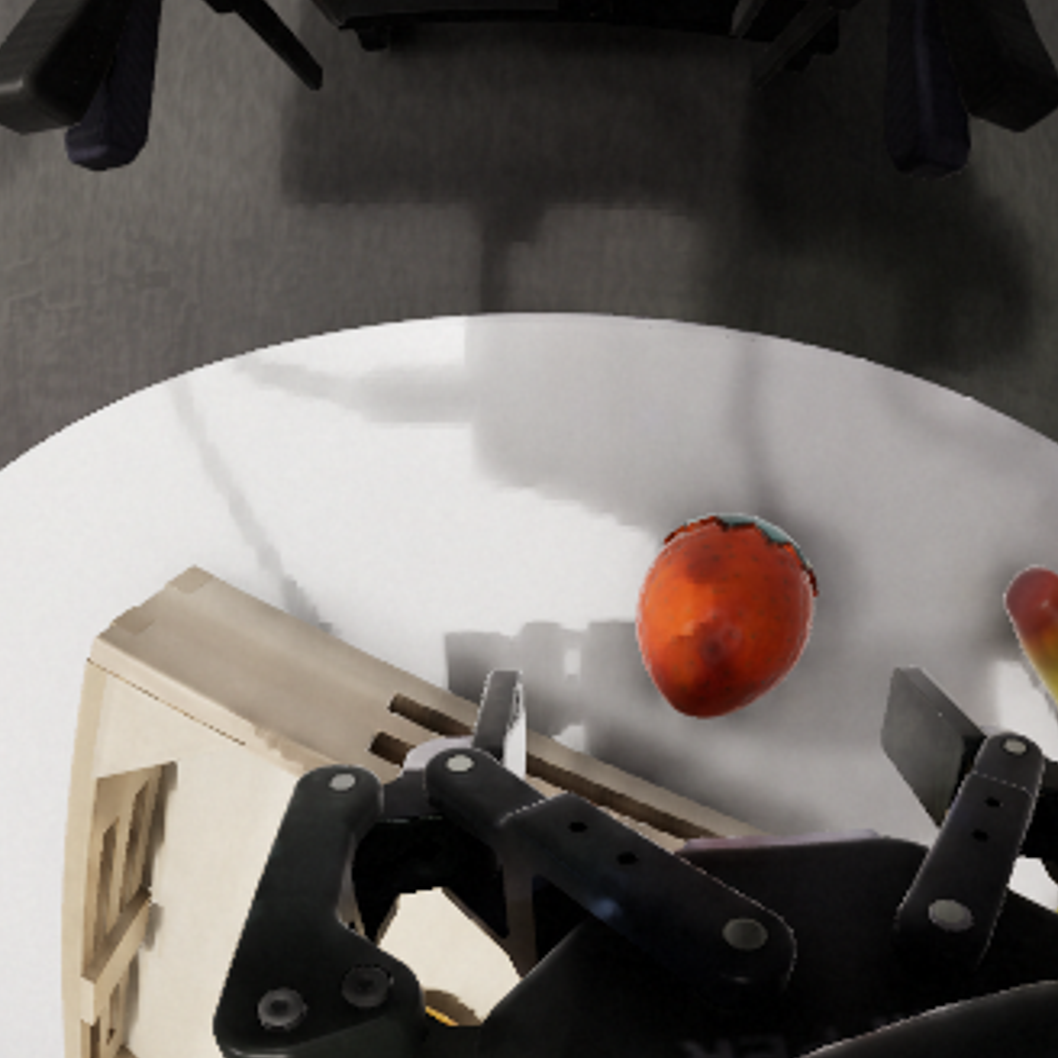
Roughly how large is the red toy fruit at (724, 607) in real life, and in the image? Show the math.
Physical size ~ 4.7 cm
Opposite edges: (651, 681), (793, 540)
Size in pixels = sqrt((793 - 651)**2 + (681 - 540)**2) = 200 px
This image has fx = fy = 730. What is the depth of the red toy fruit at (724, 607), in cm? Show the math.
Distance from the camera = focal length * physical size / size in pixels = 730 * 4.7 / 200 = 17.2 cm
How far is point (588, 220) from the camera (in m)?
0.80
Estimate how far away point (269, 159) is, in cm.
74.4
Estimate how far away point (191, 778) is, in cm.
20.7
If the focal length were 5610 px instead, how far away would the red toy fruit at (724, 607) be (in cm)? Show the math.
Distance from the camera = focal length * physical size / size in pixels = 5610 * 4.7 / 200 = 131.8 cm
